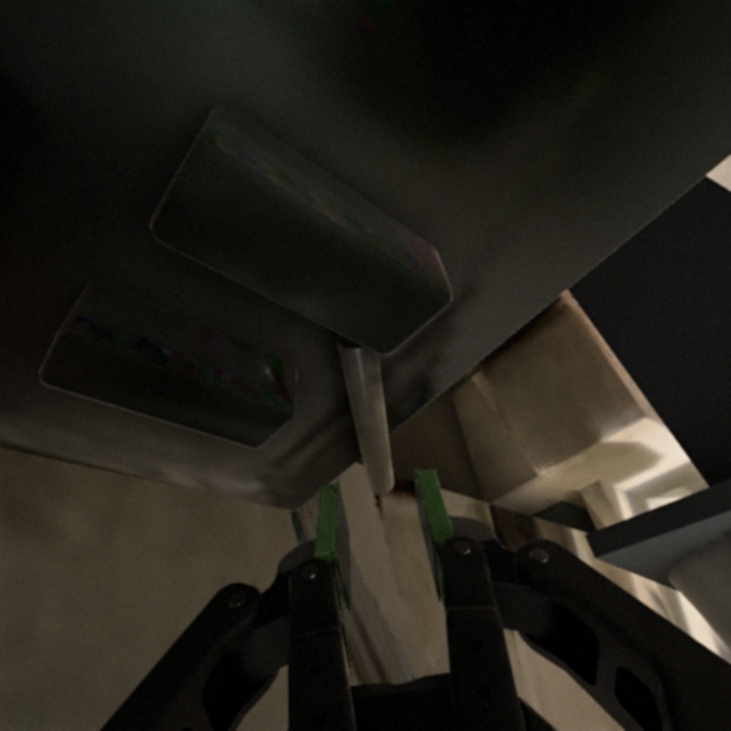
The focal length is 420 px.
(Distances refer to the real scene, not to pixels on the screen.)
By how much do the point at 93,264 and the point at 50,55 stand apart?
0.176 feet

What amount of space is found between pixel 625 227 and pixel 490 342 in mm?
58

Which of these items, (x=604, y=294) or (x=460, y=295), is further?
(x=604, y=294)

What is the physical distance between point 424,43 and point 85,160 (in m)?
0.09

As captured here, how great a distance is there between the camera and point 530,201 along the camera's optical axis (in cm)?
12.6

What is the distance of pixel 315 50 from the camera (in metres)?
0.10

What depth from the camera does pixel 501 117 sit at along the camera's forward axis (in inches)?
4.26

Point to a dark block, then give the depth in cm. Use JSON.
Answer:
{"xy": [271, 198], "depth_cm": 9.3}

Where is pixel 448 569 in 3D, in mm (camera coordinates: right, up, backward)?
(21, -52, -107)

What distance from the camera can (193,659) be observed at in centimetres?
9.4

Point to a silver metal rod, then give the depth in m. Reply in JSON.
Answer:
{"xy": [366, 408], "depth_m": 0.168}

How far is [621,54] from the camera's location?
0.330 ft

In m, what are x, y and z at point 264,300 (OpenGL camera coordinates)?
(-0.035, 0.022, -0.143)

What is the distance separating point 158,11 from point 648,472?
4.029 ft

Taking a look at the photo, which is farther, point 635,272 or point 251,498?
point 635,272

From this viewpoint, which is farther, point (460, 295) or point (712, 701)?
point (460, 295)

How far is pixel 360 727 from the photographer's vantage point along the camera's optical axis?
0.08m

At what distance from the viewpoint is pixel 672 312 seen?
0.928 feet

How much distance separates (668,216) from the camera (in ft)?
1.03
